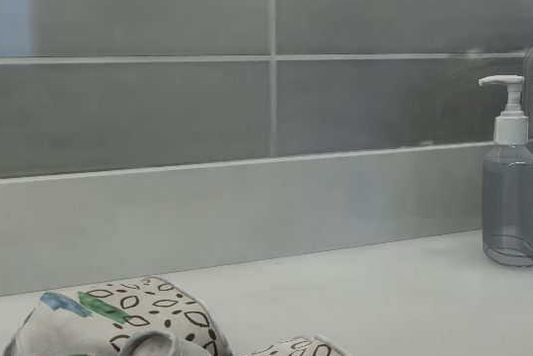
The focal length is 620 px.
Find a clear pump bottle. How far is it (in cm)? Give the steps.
Pixel: (521, 178)
Endpoints: (510, 145), (510, 267)
Size in the image = 267 - 145 = 122 px
Actual size ≈ 11.1 cm
Depth = focal length × actual size / size in the image = 620 × 11.1 / 122 = 56.4 cm
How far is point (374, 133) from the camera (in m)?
0.676
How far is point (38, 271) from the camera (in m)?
0.538
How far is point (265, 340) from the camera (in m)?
0.425
